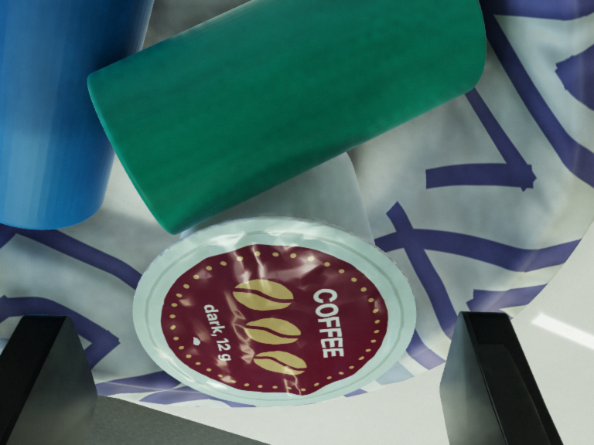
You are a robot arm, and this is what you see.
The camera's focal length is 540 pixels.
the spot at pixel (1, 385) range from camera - 2.9 inches
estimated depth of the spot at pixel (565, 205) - 3.6 inches
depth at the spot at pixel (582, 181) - 3.5 inches
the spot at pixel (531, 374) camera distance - 3.0 inches
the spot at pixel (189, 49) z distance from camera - 3.1 inches
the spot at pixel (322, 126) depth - 3.3 inches
